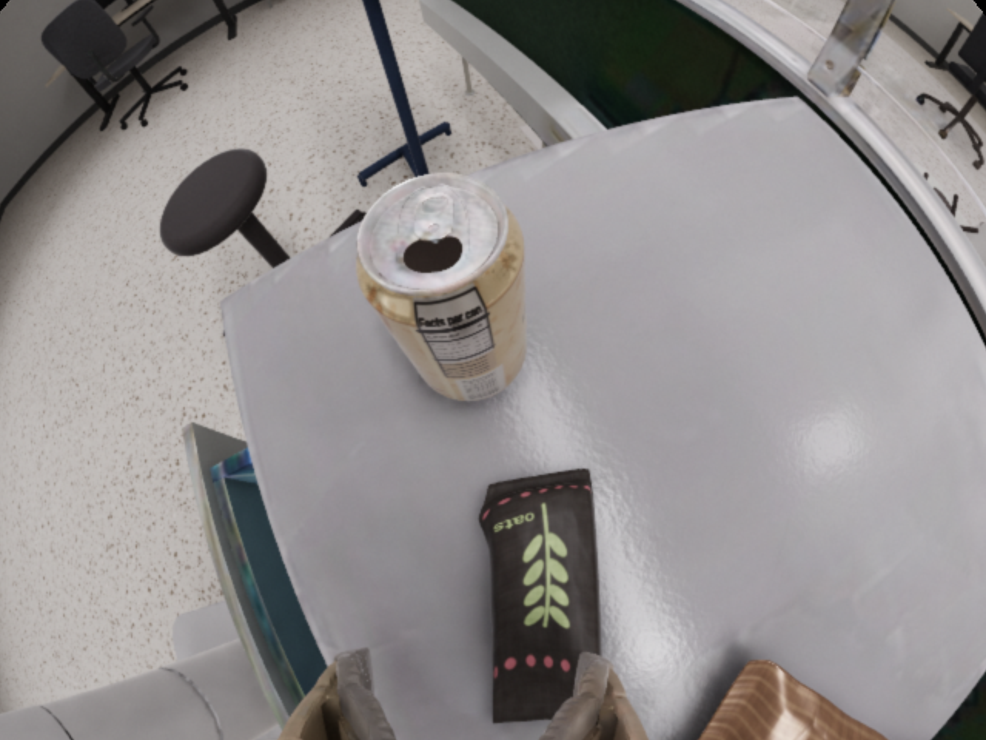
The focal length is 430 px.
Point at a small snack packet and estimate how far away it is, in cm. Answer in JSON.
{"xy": [553, 612], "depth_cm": 20.2}
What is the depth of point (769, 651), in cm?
19.7
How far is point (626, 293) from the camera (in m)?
0.263
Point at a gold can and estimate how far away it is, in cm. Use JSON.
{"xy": [459, 338], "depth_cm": 16.1}
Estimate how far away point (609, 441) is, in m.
0.240
